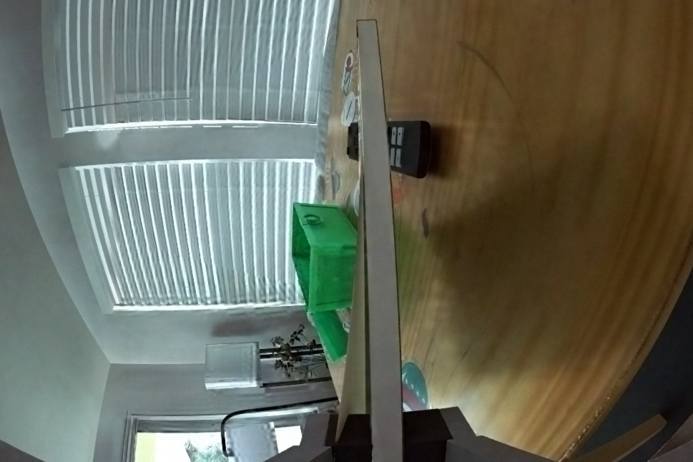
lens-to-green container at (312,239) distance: 35.0 cm
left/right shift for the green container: 5.0 cm left
